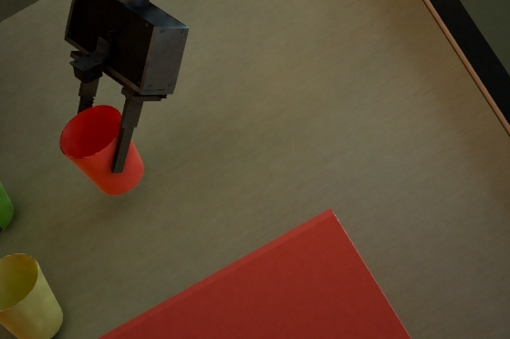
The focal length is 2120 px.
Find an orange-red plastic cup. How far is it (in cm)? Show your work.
Location: (99, 128)
Endpoints: (74, 116), (139, 180)
Apparent size = √((139 - 74)² + (180 - 116)²) = 91 px
True size ≈ 10.2 cm
Distance = focal length × true size / apparent size = 2120 × 10.2 / 91 = 237.6 cm
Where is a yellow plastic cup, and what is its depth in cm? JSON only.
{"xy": [17, 298], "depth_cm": 232.9}
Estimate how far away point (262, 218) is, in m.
2.307
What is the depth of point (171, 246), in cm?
233.1
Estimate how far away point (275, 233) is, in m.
2.283
